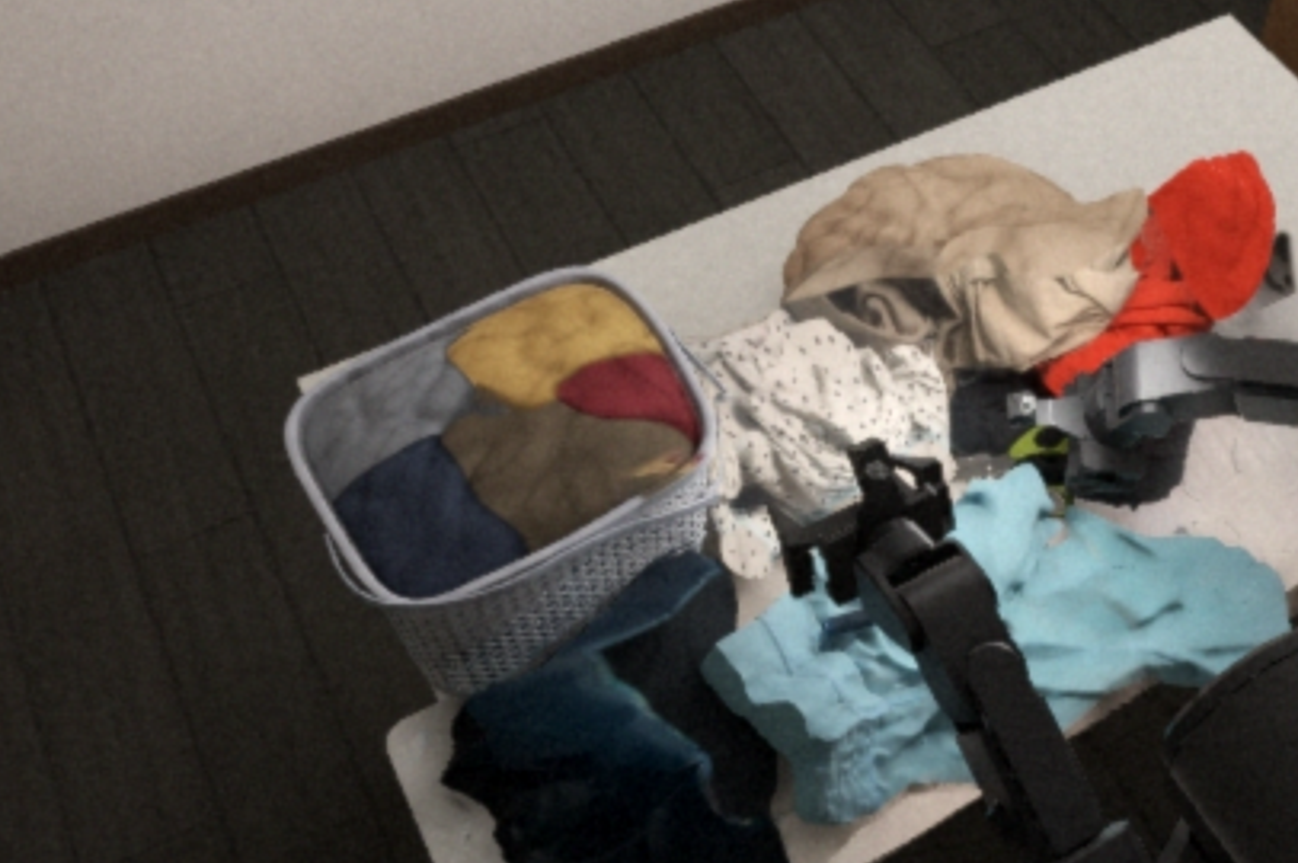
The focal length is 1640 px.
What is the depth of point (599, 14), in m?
2.98
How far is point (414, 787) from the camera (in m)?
1.45
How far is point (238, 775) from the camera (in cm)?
222.6
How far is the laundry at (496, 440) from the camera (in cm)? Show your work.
True size ≈ 30.9 cm
Endpoints: (339, 519), (664, 357)
Size in the image = √((664 - 339)² + (519 - 357)²) = 363 px
Depth = focal length · true size / size in the image = 1640 · 30.9 / 363 = 139.6 cm
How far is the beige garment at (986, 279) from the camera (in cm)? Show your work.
True size ≈ 34.0 cm
Endpoints: (796, 239), (1121, 309)
Size in the image = √((1121 - 796)² + (309 - 239)²) = 332 px
Depth = focal length · true size / size in the image = 1640 · 34.0 / 332 = 168.0 cm
